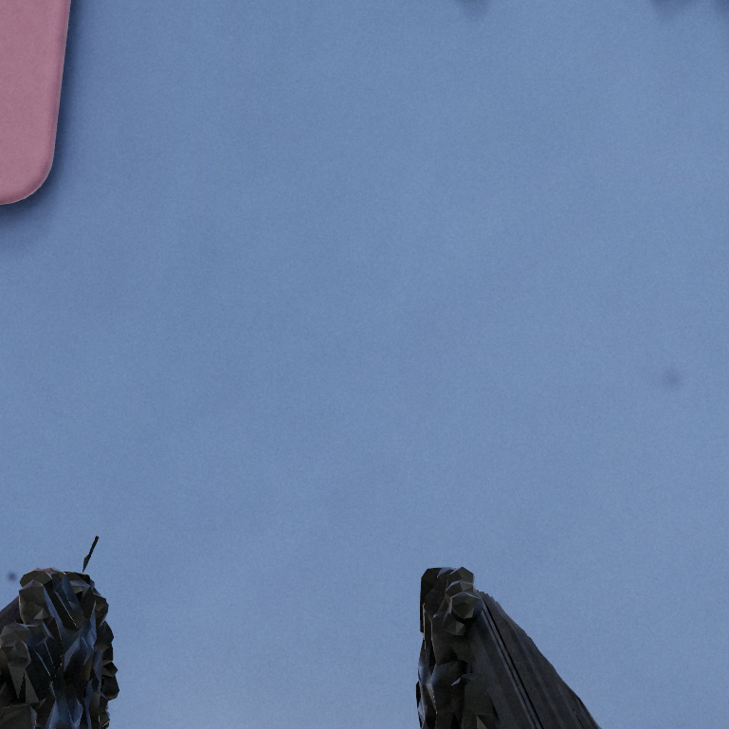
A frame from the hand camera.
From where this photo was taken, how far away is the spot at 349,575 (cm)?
31.1 cm
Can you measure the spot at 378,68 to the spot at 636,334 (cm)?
7.9 cm
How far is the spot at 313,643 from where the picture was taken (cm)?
31.3 cm
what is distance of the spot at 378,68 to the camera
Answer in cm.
29.3 cm
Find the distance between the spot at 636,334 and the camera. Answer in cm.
30.6 cm
